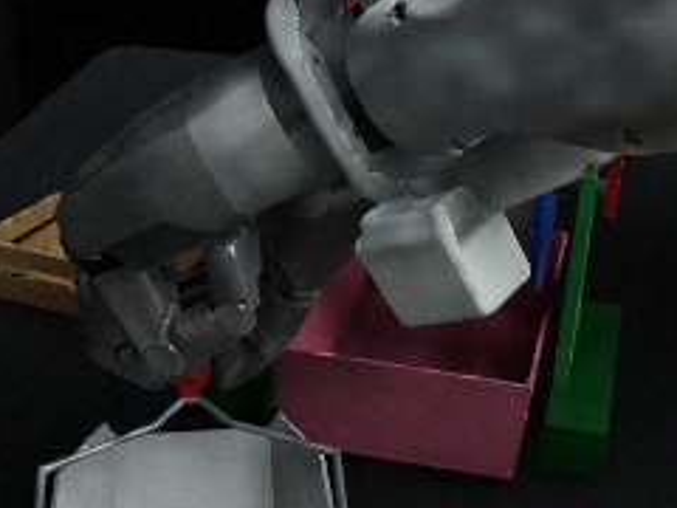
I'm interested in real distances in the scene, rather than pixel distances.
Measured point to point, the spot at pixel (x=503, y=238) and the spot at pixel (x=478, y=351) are 29cm apart.
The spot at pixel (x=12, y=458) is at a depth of 59cm.
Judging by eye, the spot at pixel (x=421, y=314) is 42cm from the camera.
